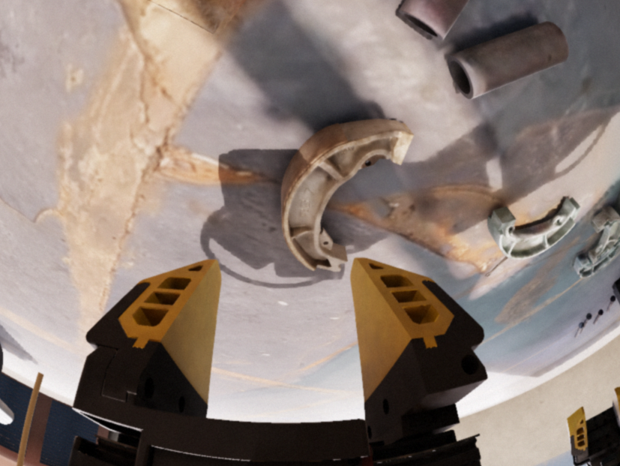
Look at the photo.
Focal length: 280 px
Question: How much depth separates the dark tube seen at <432, 1> from the grey brake shoe seen at <504, 236>? Report lengths in cm.
Answer: 13.2

Question: Depth of the spot at <373, 251> from the viewer? Report lengths in cm.
Answer: 24.7

Question: Say which is nearer to the lens: the spot at <592, 202> or the spot at <45, 180>.
Answer: spot at <45, 180>

Question: So how far is the spot at <373, 251> from the brown brake shoe seen at <310, 190>? Report lengths in cm.
Answer: 10.0

Question: Is the spot at <106, 67> nearer the camera than the spot at <446, 126> is?
Answer: Yes.

Question: distance camera the spot at <253, 86>
Report lengths in cm.
Answer: 13.9

Question: Guess how far the brown brake shoe seen at <310, 190> is from the lens. Report lengths in cm.
Answer: 17.6

Question: Is the spot at <459, 73> out past 28 cm from the camera?
Answer: No.

